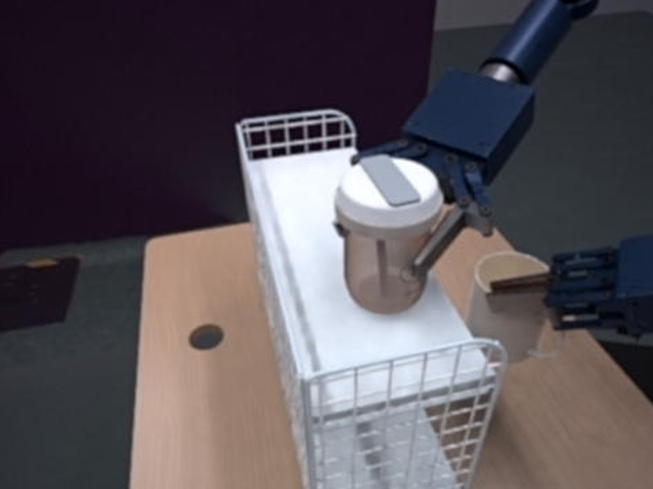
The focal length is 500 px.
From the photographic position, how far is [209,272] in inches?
31.07

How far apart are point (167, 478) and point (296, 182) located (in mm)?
355

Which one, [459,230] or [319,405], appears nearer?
[319,405]

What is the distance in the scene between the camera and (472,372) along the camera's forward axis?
1.250 feet

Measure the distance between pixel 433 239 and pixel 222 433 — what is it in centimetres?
35.3

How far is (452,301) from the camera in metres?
0.73

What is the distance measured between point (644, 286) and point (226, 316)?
1.682ft

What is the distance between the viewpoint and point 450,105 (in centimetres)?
43.3

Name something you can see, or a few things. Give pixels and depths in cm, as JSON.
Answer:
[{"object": "translucent brown cup", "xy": [380, 253], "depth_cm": 37.4}]

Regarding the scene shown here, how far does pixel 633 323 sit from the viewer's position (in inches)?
15.45

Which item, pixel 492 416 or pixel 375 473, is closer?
pixel 375 473

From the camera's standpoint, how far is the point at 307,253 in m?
0.50

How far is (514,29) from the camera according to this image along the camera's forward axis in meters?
0.46

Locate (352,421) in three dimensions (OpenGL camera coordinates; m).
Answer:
(0.019, -0.128, -0.365)

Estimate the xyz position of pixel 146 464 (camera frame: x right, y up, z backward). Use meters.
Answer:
(-0.194, -0.238, -0.544)

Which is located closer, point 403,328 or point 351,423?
point 351,423

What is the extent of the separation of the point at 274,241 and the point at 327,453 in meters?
0.23

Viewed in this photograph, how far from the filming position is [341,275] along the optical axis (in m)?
0.47
